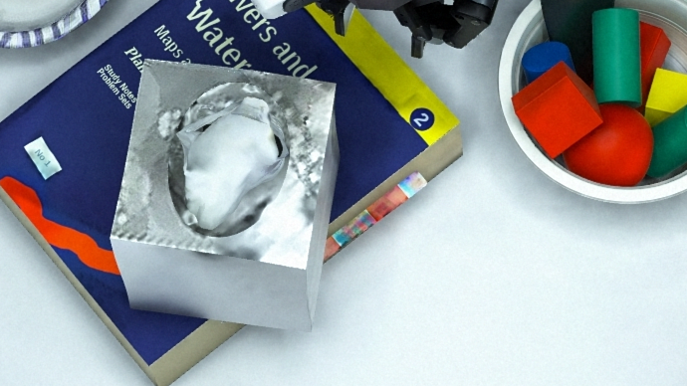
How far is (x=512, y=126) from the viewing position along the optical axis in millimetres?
1922

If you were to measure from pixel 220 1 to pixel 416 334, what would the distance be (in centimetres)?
23.9

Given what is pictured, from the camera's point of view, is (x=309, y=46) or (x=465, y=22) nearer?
(x=465, y=22)

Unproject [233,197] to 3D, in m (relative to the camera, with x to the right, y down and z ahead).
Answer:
(-0.061, 0.002, 1.779)

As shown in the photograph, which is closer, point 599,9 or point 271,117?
point 271,117

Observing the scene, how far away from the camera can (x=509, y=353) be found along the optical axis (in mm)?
1941

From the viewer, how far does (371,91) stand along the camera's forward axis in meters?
1.948

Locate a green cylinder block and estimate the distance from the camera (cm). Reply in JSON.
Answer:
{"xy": [621, 25], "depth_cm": 193.2}

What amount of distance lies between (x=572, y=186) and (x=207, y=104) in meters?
0.240

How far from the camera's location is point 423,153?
193.8cm

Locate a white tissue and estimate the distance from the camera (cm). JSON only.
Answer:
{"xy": [220, 152], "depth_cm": 175.8}

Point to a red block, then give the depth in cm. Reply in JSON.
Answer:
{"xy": [552, 112], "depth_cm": 190.5}

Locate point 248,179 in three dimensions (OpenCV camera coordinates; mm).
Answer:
(-53, -7, 1777)

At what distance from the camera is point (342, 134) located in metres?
1.940

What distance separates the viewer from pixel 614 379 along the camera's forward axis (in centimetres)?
193.5

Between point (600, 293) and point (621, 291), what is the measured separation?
0.013 meters

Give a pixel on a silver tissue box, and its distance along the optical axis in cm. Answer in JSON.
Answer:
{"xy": [197, 267], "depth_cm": 181.2}

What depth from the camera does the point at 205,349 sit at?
6.349 ft

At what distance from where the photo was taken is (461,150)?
1974 millimetres

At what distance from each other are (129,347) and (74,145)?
5.08 inches
